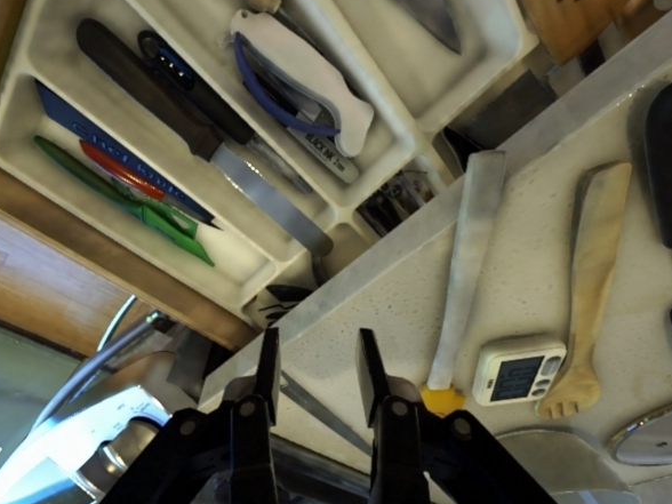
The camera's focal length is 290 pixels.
Work out how the tool tip must move in its own frame to touch the yellow spatula near (442, 400).
right 0.126 m, down 0.146 m and forward 0.069 m
With respect to the gripper, is the icing spatula near (98, 52) located on the left or on the right?
left
sideways move needed to align with the spot at (221, 484)?
left 0.128 m
How should the TCP move, along its own three axes, to reach the kitchen timer?
right 0.175 m, down 0.109 m and forward 0.065 m
Is the robot's tool lined up with the spot at (346, 246), allowing 0.04 m of error?
no
